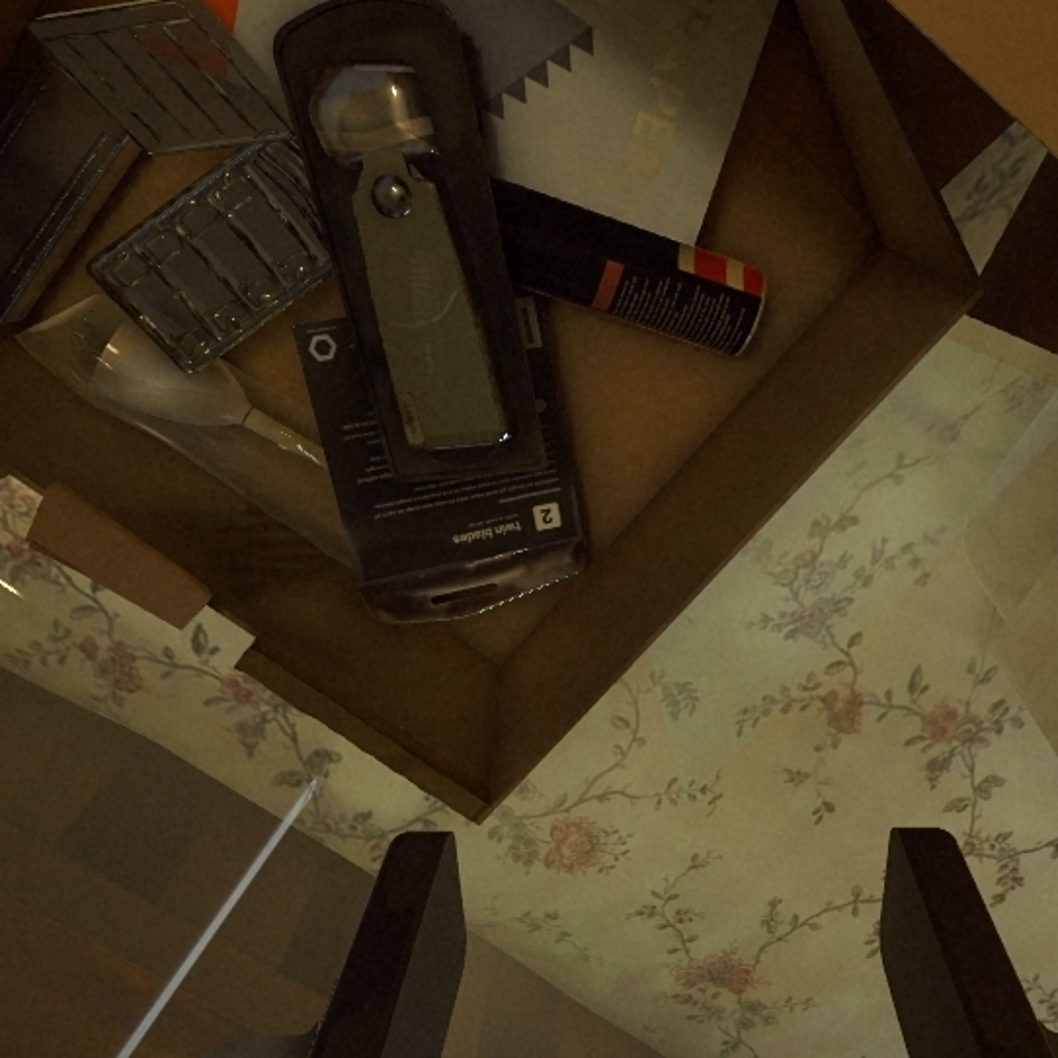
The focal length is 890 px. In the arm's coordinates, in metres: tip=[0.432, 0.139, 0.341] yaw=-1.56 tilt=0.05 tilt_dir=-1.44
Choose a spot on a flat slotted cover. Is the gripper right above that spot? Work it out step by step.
Flat slotted cover: at (145, 45)
Where the gripper would land: (633, 394)
Error right in the image: about -0.149 m
Error up in the image: about 0.122 m
Image right, in the arm's axes = (cos(yaw), sin(yaw)) = (cos(-1.56), sin(-1.56)) = (0.011, -1.000)
Image up, in the arm's axes = (-sin(yaw), cos(yaw)) = (1.000, 0.011)
Move = error right * image right + error up * image up = -0.149 * (0.011, -1.000) + 0.122 * (1.000, 0.011) = (0.120, 0.150) m
New position = tip + move = (0.432, 0.139) + (0.120, 0.150) = (0.552, 0.289) m
Distance to move = sqrt(0.120^2 + 0.150^2) = 0.192 m
Lined up (within 0.02 m)? 0.192 >= 0.02, so no
